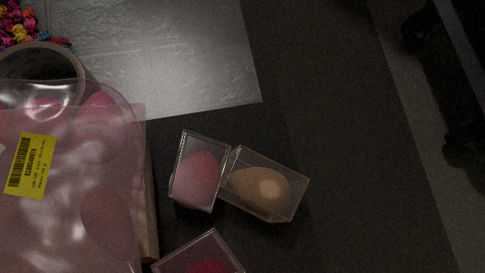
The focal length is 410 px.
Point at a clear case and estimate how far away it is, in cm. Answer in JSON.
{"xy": [195, 190], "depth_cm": 34.7}
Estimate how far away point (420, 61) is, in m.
1.32
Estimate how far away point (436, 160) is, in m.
1.22
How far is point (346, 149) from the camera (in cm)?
121.0
